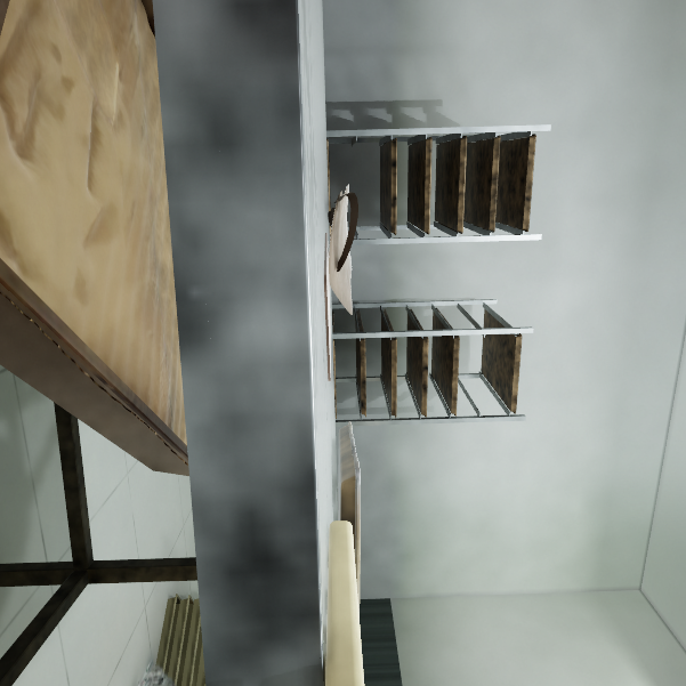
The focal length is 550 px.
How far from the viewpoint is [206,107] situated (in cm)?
16.1

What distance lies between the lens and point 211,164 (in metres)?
0.164

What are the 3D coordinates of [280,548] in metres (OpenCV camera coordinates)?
(-0.021, 0.069, 0.184)

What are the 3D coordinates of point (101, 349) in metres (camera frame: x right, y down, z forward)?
(-0.251, 0.007, 0.565)

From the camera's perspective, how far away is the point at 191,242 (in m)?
0.167

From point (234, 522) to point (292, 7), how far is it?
16.0 centimetres

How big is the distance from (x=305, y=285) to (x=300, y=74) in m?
0.062

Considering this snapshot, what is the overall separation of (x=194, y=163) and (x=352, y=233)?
531 mm

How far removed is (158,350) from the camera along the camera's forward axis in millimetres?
738

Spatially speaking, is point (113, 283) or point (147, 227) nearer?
point (113, 283)

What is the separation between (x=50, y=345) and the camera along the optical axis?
1.550 feet

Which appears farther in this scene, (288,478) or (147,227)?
(147,227)

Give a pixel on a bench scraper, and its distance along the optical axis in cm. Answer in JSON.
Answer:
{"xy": [343, 684], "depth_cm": 17.8}

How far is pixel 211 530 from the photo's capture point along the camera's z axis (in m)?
0.182

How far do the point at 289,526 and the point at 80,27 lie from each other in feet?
1.908

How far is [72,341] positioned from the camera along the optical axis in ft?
1.434

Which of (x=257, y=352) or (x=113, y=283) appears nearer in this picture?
(x=257, y=352)

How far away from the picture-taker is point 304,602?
0.614 feet
